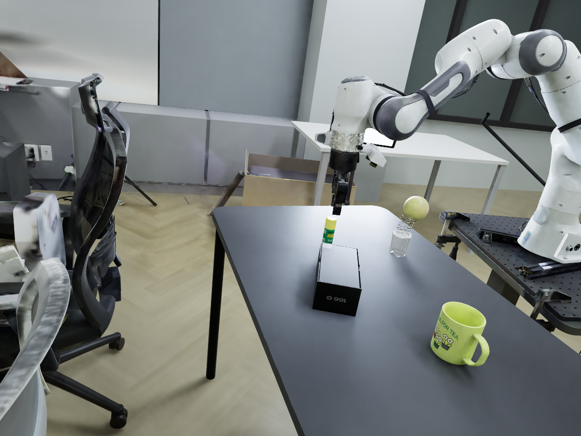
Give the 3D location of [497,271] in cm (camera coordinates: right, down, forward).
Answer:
(62.7, 16.1, 123.9)

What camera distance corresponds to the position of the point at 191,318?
199.0cm

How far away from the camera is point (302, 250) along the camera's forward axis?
47.15 inches

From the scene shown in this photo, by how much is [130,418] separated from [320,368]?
3.324 ft

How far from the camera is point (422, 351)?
85.4 cm

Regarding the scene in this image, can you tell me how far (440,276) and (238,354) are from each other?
101.6cm

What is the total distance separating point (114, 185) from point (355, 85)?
654 mm

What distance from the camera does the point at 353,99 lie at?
987 millimetres

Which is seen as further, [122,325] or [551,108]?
[122,325]

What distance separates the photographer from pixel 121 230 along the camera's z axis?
8.881 ft

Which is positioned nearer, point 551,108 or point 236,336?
point 551,108

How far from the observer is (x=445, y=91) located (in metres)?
0.97

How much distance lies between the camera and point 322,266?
3.196 feet

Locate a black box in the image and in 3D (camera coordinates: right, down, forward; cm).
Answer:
(332, 265), at (10.1, 11.3, 98.7)

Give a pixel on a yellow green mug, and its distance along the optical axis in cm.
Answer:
[466,324], 87.0 cm

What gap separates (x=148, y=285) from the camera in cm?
218.5

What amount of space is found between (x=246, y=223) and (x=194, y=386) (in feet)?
2.46

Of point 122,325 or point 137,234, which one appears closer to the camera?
point 122,325

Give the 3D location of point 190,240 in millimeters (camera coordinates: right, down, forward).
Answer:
(-656, 150, 2705)
